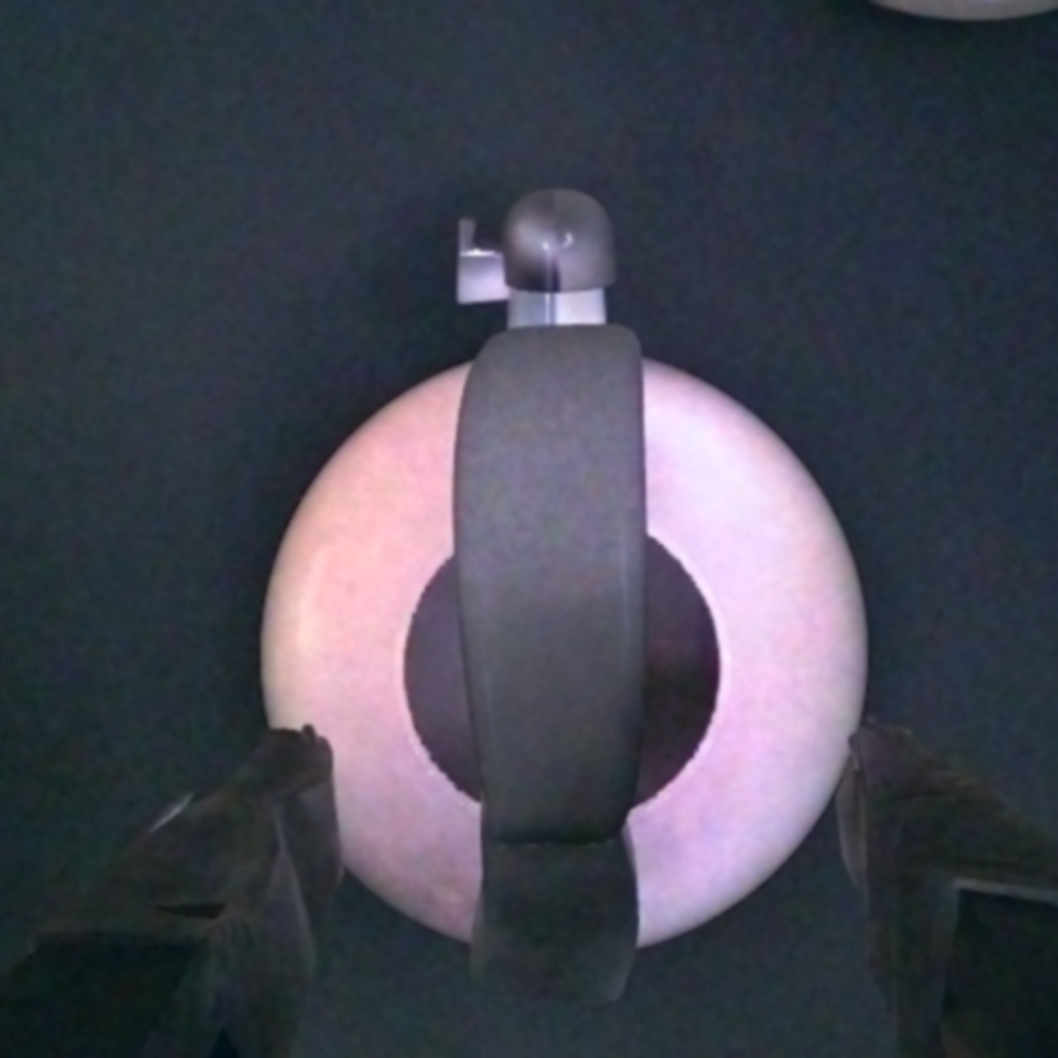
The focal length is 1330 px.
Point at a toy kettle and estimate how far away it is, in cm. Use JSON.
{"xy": [666, 602], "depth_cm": 28.6}
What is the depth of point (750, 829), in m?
0.231
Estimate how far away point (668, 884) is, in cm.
22.9
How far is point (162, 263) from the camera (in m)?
0.289
